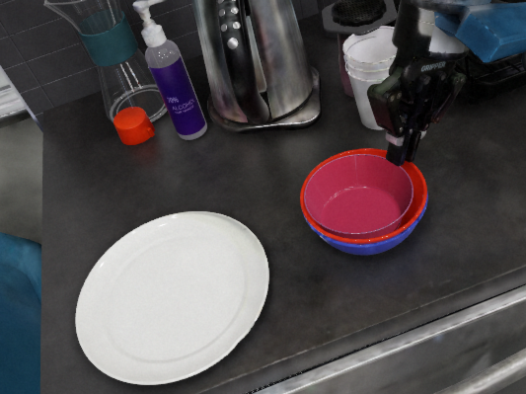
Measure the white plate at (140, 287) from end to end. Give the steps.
Real span ≈ 22.5 cm
Edges: (80, 344), (264, 252)
Apparent span = √((264 − 80)² + (344 − 252)²) = 206 px
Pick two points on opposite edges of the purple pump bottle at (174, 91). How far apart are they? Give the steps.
Real span ≈ 4.5 cm
Edges: (161, 96), (192, 85)
Apparent span = √((192 − 161)² + (96 − 85)²) = 33 px
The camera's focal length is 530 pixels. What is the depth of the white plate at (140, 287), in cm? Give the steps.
Distance from the camera = focal length × real span / apparent span = 530 × 22.5 / 206 = 57.9 cm
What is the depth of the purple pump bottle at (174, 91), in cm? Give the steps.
Distance from the camera = focal length × real span / apparent span = 530 × 4.5 / 33 = 72.3 cm
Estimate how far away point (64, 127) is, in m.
0.887
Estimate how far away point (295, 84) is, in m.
0.743
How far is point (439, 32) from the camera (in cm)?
48.0
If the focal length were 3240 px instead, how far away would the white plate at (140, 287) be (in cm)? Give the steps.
Distance from the camera = focal length × real span / apparent span = 3240 × 22.5 / 206 = 353.9 cm
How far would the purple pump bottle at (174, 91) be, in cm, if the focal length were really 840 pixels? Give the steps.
Distance from the camera = focal length × real span / apparent span = 840 × 4.5 / 33 = 114.5 cm
